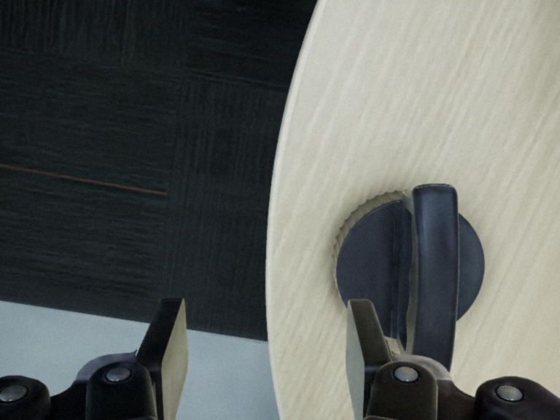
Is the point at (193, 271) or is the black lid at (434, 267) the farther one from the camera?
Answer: the point at (193, 271)
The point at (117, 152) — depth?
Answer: 95 cm
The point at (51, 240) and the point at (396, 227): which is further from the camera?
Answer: the point at (51, 240)
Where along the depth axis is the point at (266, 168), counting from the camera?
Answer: 96 cm
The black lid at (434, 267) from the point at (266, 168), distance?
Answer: 76 cm
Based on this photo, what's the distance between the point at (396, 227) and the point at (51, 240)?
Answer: 86 cm
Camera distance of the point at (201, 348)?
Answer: 96 cm
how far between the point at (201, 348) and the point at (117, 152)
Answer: 36 cm
